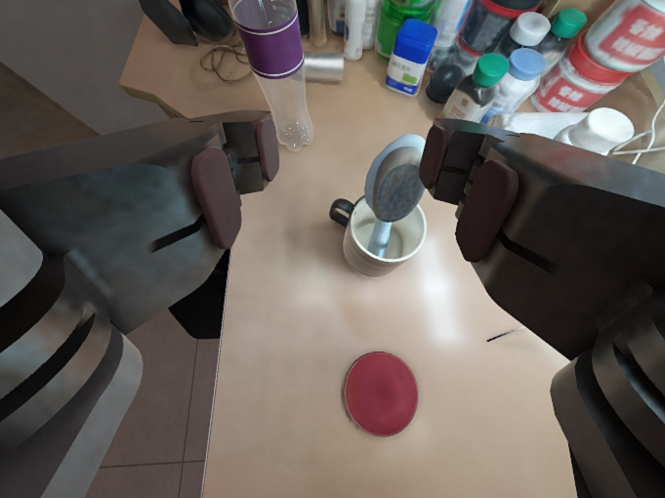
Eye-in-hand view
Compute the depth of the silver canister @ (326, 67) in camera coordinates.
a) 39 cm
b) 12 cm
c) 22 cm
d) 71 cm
a

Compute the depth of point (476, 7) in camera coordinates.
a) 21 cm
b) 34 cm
b

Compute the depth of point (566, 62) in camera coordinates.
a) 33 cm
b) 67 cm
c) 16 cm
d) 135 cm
a

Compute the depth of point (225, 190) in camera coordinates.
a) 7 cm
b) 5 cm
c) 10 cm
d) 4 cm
a

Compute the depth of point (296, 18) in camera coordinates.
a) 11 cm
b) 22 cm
b

